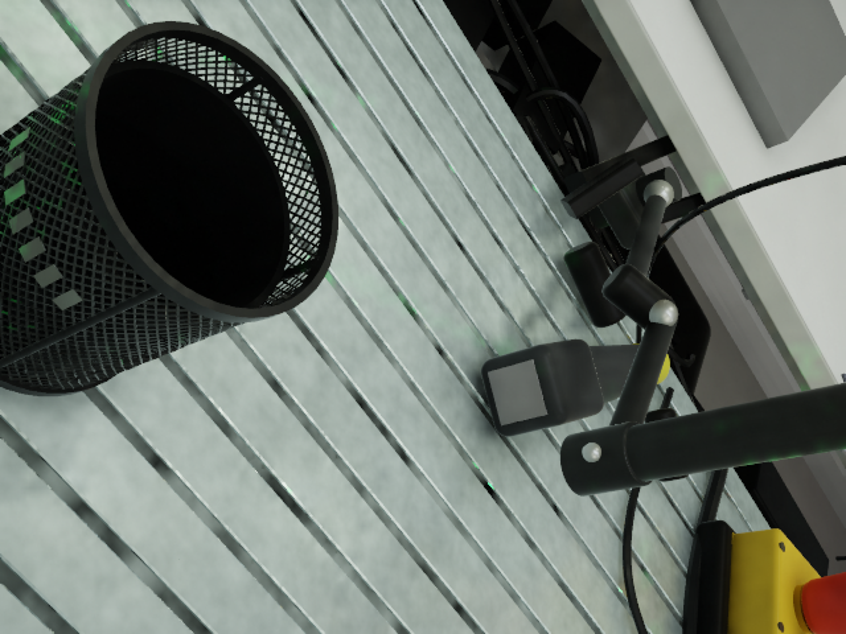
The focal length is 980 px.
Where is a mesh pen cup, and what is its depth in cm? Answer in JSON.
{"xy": [165, 180], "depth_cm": 32.2}
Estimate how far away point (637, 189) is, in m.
0.608
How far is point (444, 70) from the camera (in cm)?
54.3
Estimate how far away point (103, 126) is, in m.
0.302
